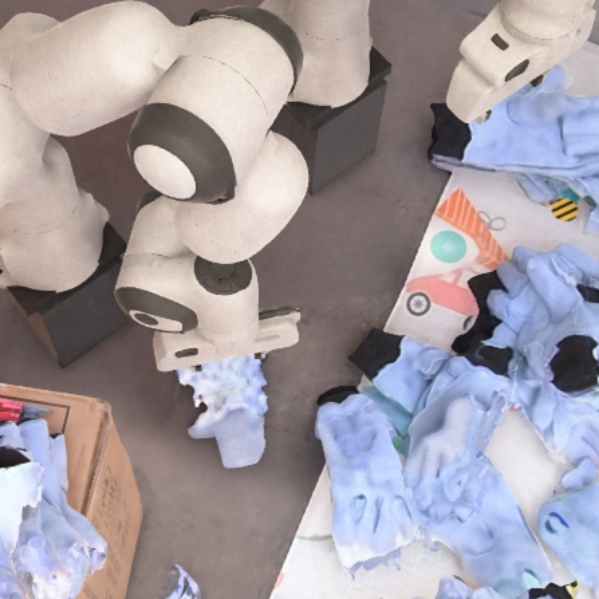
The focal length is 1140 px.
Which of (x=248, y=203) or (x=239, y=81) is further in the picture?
(x=248, y=203)

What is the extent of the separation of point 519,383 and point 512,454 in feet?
0.373

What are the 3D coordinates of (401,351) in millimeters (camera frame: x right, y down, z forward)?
(154, 79, 1725)

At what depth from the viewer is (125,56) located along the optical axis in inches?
41.82

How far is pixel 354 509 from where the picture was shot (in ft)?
5.127

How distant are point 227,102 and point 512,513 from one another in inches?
33.95

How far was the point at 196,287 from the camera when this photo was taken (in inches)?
53.49

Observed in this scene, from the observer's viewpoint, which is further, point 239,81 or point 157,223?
point 157,223

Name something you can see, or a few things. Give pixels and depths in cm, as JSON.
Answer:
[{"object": "light blue glove", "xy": [550, 424], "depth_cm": 166.5}]

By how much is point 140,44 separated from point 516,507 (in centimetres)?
91.9

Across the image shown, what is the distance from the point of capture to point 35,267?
1.523 meters

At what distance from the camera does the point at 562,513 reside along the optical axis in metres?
1.613

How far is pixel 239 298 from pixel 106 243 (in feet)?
1.034

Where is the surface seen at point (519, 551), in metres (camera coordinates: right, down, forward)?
(0.308, 0.353, 1.593)

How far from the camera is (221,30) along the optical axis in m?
1.085

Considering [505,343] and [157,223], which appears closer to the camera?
[157,223]

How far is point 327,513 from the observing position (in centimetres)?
165.7

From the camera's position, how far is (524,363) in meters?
1.676
